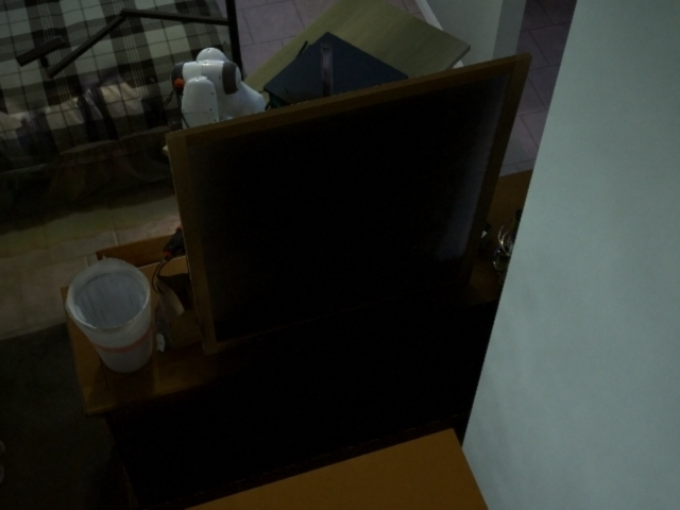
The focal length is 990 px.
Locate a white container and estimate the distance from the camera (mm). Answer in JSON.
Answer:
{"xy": [103, 304], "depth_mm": 3043}

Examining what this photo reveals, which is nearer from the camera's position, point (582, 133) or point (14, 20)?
point (582, 133)

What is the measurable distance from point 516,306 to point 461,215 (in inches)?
12.42

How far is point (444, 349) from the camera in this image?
3472 mm

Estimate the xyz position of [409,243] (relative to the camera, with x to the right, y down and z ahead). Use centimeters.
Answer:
(20.9, -3.4, 298.5)

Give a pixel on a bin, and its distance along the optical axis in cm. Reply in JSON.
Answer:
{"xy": [121, 359], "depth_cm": 301.7}

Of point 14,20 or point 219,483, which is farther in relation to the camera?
point 14,20

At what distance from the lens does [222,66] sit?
304.9cm

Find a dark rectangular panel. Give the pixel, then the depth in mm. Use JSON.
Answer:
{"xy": [388, 192], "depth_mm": 2717}

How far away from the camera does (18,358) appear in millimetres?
4123

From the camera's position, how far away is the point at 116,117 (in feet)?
13.67

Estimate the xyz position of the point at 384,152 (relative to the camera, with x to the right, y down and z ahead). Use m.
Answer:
(0.113, -0.264, 2.554)

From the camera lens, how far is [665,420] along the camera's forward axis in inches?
87.37

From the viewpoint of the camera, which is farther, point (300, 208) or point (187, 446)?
point (187, 446)

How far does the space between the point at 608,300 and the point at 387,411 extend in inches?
60.16

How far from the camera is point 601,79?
83.09 inches

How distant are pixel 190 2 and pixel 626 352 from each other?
2.79m

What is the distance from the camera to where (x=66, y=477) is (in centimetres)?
381.7

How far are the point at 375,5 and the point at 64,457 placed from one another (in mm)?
2269

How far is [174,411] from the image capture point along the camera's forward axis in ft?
10.53
